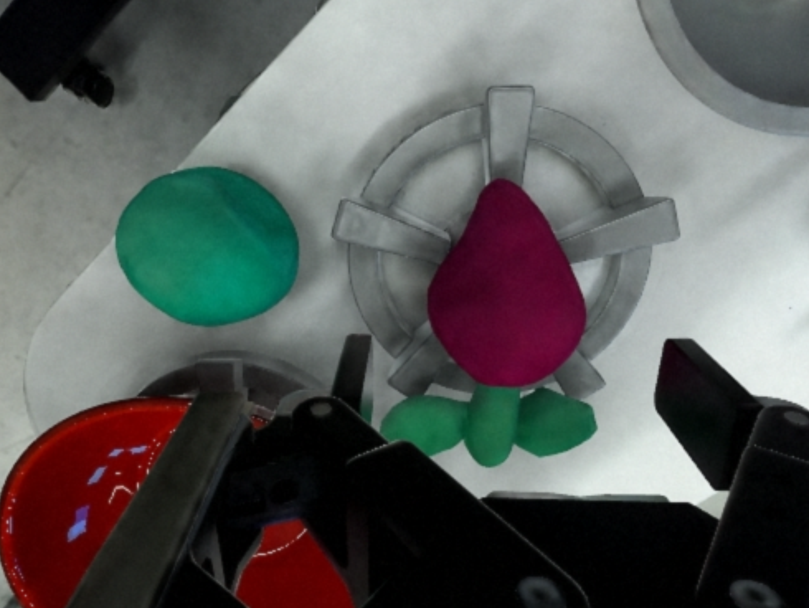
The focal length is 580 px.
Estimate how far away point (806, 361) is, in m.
0.273
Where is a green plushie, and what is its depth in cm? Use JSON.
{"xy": [192, 268], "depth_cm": 21.0}
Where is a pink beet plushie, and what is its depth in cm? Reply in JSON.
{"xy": [504, 253], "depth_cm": 20.0}
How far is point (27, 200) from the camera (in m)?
0.712
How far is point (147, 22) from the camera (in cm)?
63.4
